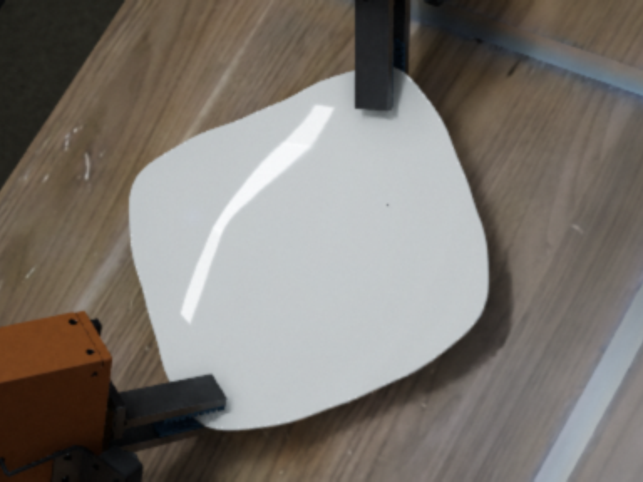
> Can you measure the white plate seen at (272, 298) to point (205, 236)?
A) 0.06 meters
B) 0.04 meters
A)
> Let me know the depth of point (216, 42).
A) 0.99 meters
B) 4.13 meters
C) 2.57 meters
D) 1.60 meters
D)
> What is the depth value of the white plate seen at (272, 298)?
A) 1.46 meters
B) 9.85 meters
C) 2.76 meters
D) 5.21 meters
A)
> What's the camera's distance to point (344, 62)?
A) 2.95 meters
B) 5.63 meters
C) 1.55 meters
D) 10.72 meters
C)
> So how far away from us is point (630, 104) in this picture?
A) 1.45 meters
B) 2.45 meters
A)
> Depth estimate for point (262, 263), please.
A) 1.05 meters
B) 1.47 meters
B)
> Say the depth of point (456, 92).
A) 1.51 meters
B) 0.88 meters
A)
> Depth to point (426, 17), please.
A) 0.85 meters
B) 1.54 meters
B)
